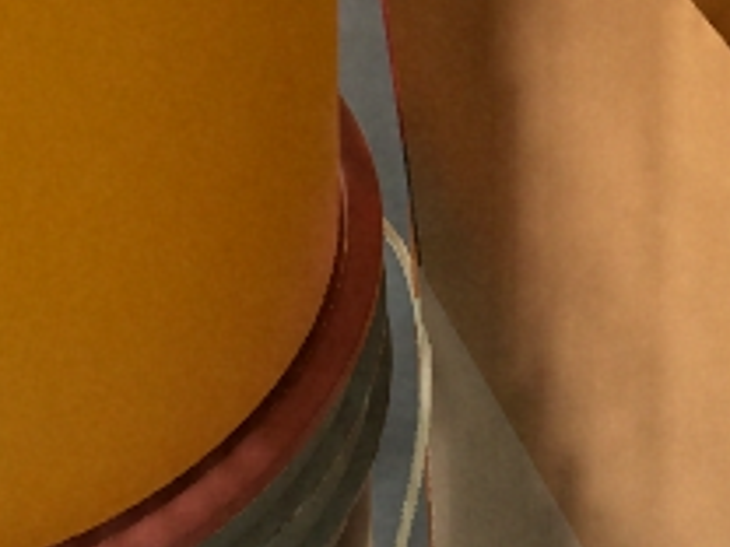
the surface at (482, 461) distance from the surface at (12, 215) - 13.4 inches
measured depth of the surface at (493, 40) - 27.4 inches
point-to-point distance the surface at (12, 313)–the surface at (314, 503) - 6.6 inches
